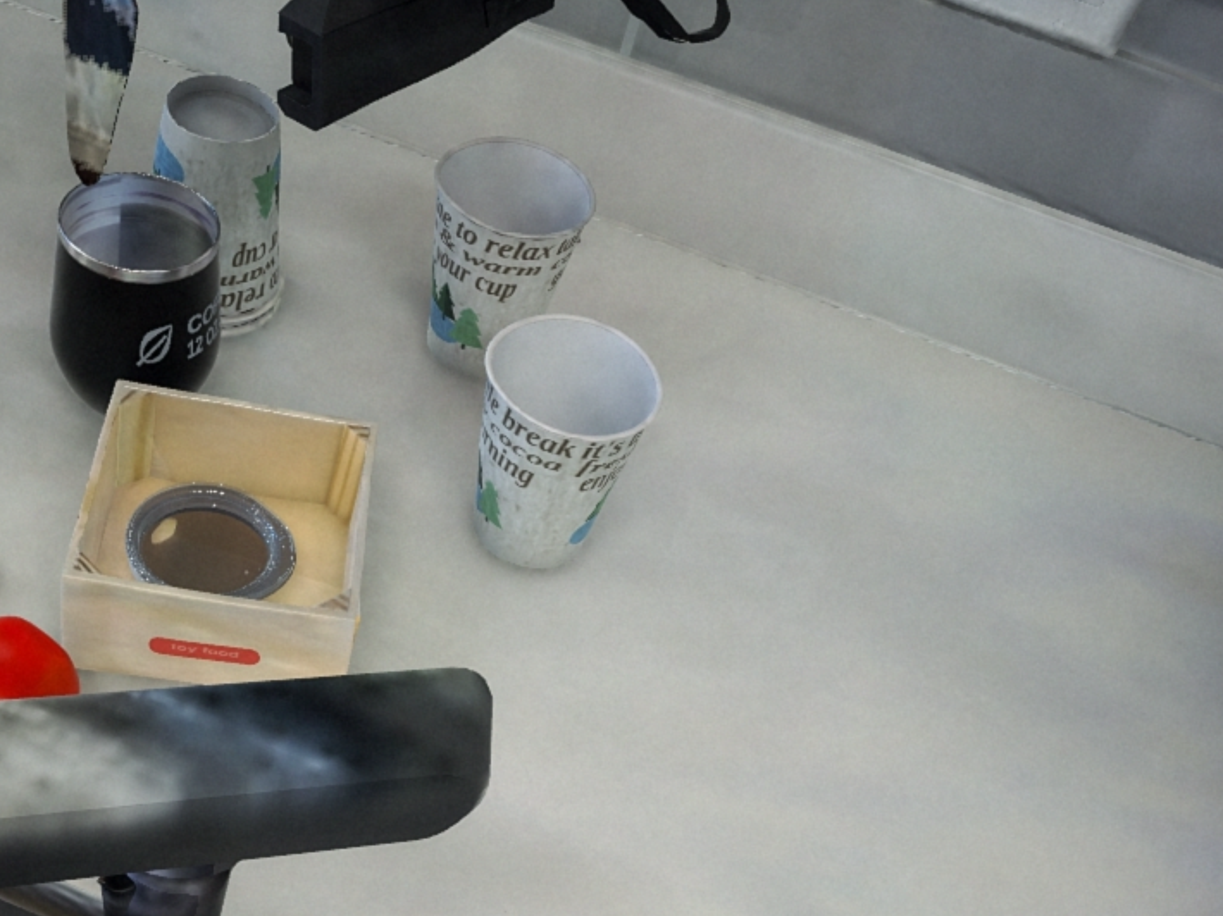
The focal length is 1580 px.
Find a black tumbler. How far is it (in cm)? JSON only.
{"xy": [109, 286], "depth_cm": 76.7}
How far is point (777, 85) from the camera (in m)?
0.96
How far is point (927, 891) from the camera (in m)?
0.76
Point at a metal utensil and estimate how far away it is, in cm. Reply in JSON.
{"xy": [107, 42], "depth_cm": 70.2}
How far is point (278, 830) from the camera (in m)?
0.39
